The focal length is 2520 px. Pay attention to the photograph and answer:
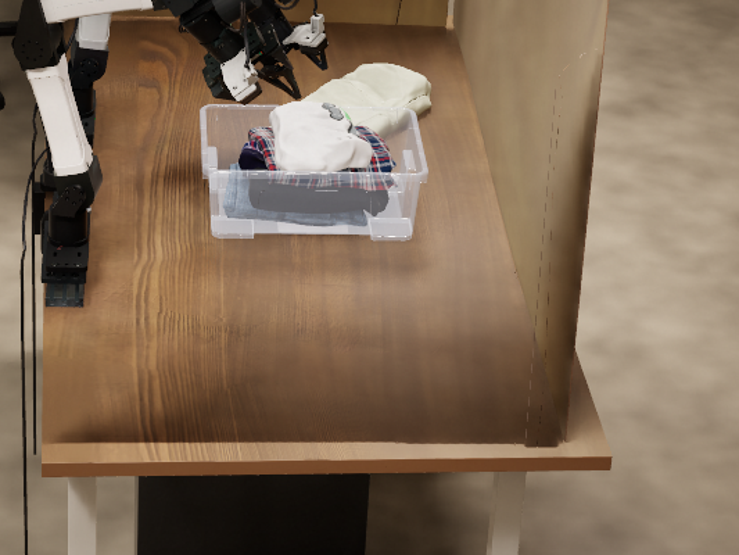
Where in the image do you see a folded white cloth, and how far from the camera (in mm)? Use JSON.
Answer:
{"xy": [298, 143], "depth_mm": 4384}

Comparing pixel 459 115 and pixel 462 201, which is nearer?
pixel 462 201

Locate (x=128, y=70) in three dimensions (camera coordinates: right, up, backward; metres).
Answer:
(-0.475, 0.408, -4.965)

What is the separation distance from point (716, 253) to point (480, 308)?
1.919 metres

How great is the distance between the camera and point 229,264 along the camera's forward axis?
4.295 metres

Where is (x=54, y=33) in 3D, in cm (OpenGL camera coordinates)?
(-50.7, 39.2, -406.3)

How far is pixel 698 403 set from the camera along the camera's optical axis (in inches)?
212.94

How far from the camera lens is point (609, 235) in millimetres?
6064

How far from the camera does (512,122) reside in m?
4.377

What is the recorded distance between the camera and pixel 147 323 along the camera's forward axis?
410.4cm

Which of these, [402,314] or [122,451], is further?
[402,314]

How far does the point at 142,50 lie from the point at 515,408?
1461 millimetres

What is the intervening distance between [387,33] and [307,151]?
0.889 m

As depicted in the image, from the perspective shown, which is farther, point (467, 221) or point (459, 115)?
point (459, 115)

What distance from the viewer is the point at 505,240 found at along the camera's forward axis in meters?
4.427

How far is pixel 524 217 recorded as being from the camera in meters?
4.243

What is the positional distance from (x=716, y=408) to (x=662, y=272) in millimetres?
600

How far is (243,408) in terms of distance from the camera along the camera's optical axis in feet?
12.776
